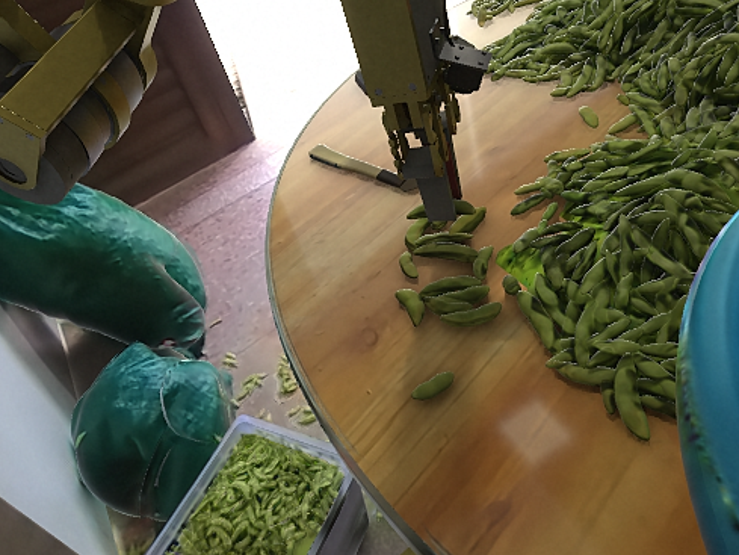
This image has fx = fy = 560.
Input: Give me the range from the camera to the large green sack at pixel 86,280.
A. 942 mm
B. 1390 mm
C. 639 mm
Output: B.
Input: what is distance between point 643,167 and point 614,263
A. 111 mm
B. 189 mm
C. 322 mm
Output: A.
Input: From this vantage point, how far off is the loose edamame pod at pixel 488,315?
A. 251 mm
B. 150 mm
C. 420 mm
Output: C.
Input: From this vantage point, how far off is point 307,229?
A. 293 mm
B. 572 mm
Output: B.
